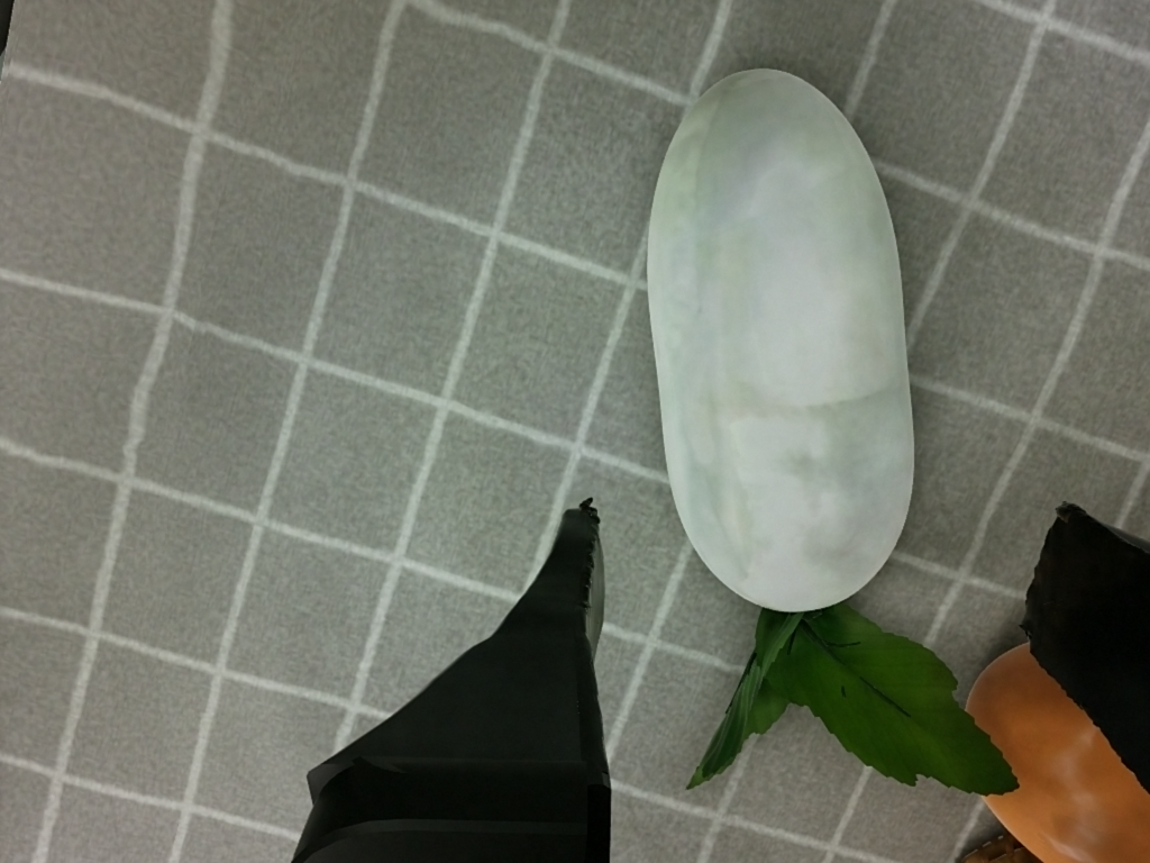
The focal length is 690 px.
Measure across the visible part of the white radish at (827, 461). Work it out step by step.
Actual size ≈ 15.4 cm
Edges: (798, 77), (849, 752)
Size in pixels = sqrt((849 - 798)^2 + (752 - 77)^2) = 677 px
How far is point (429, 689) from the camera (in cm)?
6.7
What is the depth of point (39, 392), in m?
0.187
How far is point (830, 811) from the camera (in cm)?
21.5
